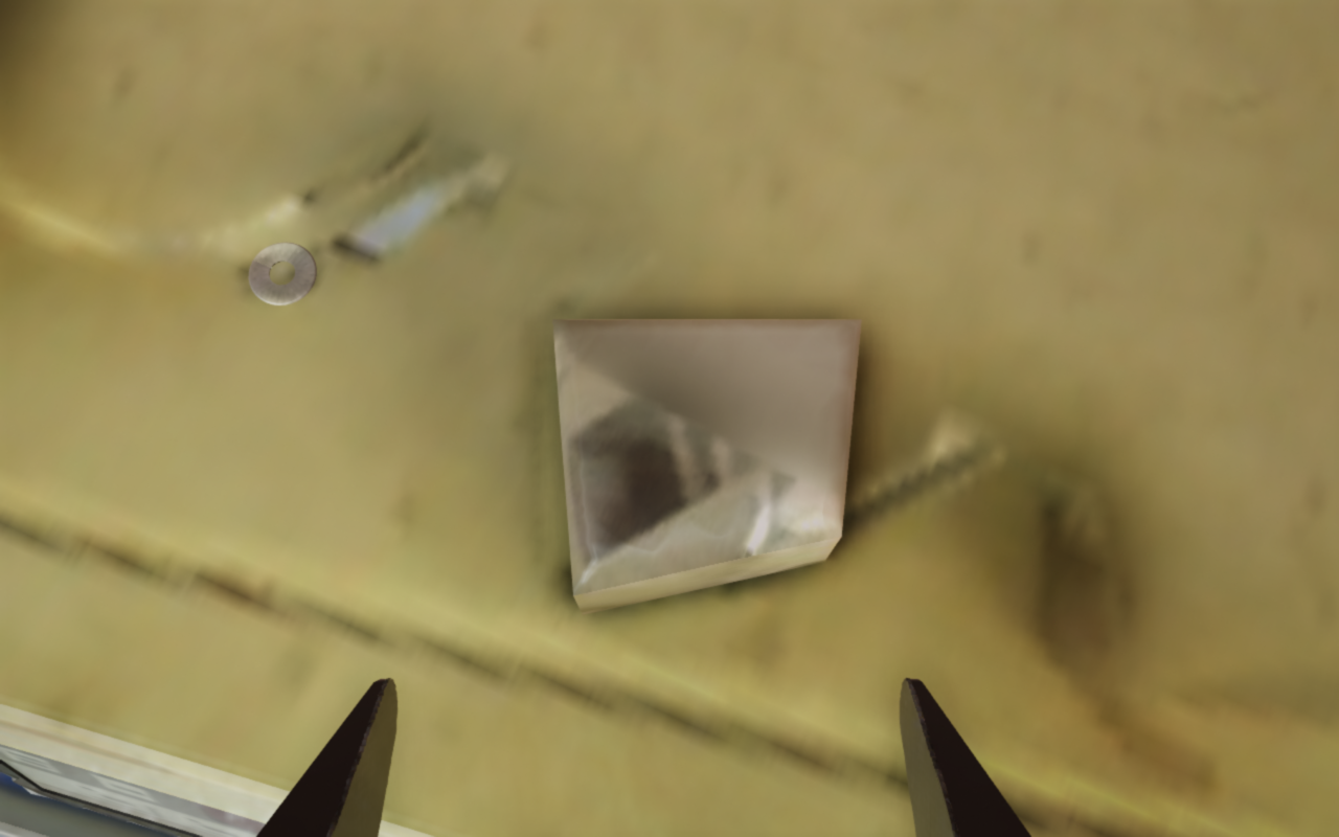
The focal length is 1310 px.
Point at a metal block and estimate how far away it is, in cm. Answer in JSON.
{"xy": [727, 423], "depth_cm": 17.1}
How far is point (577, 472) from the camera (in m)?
0.170
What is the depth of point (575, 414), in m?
0.172
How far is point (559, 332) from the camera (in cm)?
17.6
